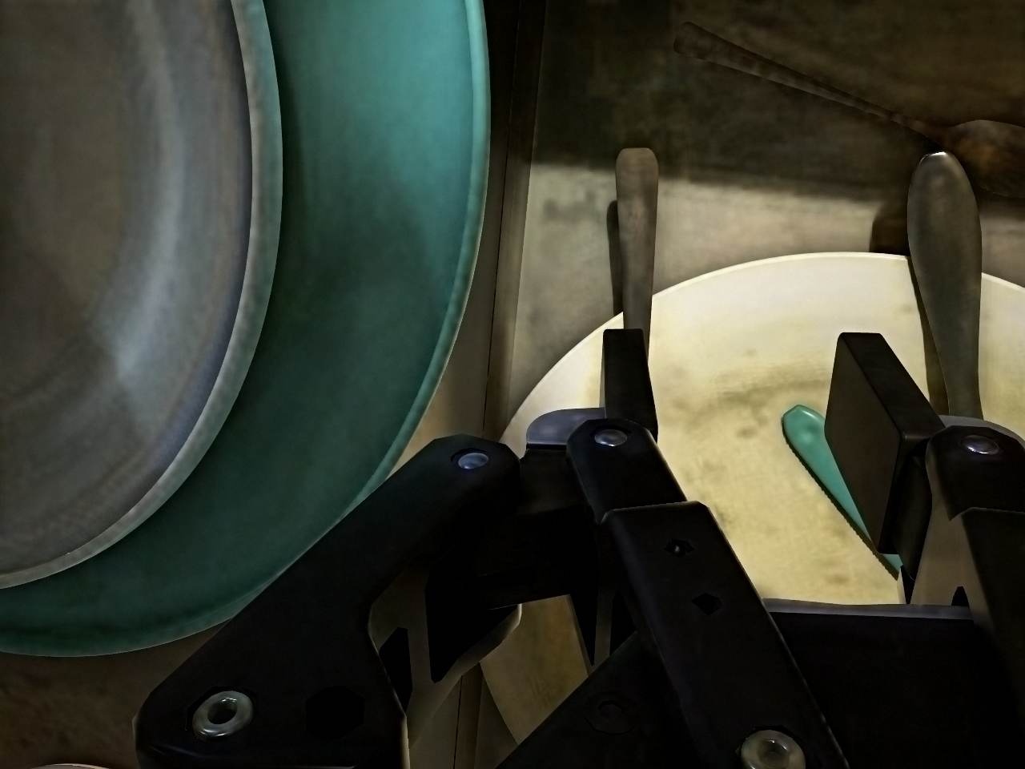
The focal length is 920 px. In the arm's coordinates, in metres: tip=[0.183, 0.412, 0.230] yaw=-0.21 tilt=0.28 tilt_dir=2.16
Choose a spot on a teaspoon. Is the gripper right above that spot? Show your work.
Teaspoon: pixel (982, 153)
Spot straight below the gripper: (753, 247)
Offset right in the picture: about 0.071 m
Offset up in the picture: about 0.035 m
Picture right, in the arm's axes = (cos(yaw), sin(yaw)) = (cos(-0.21), sin(-0.21)) = (0.978, -0.208)
Picture up, in the arm's axes = (-sin(yaw), cos(yaw)) = (0.208, 0.978)
Move = offset right * picture right + offset up * picture up = 0.071 * (0.978, -0.208) + 0.035 * (0.208, 0.978) = (0.077, 0.019) m
New position = tip + move = (0.183, 0.412) + (0.077, 0.019) = (0.260, 0.431) m
Length of the move = sqrt(0.077^2 + 0.019^2) = 0.079 m
Lined up (within 0.02 m)? 0.079 >= 0.02, so no
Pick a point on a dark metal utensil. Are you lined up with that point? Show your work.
Dark metal utensil: pixel (950, 310)
Spot straight below the gripper: (753, 247)
Offset right in the picture: about 0.062 m
Offset up in the picture: about -0.013 m
Picture right, in the arm's axes = (cos(yaw), sin(yaw)) = (cos(-0.21), sin(-0.21)) = (0.978, -0.208)
Picture up, in the arm's axes = (-sin(yaw), cos(yaw)) = (0.208, 0.978)
Move = offset right * picture right + offset up * picture up = 0.062 * (0.978, -0.208) + (-0.013) * (0.208, 0.978) = (0.058, -0.026) m
New position = tip + move = (0.183, 0.412) + (0.058, -0.026) = (0.241, 0.386) m
Length of the move = sqrt(0.058^2 + (-0.026)^2) = 0.064 m
Lined up (within 0.02 m)? 0.064 >= 0.02, so no
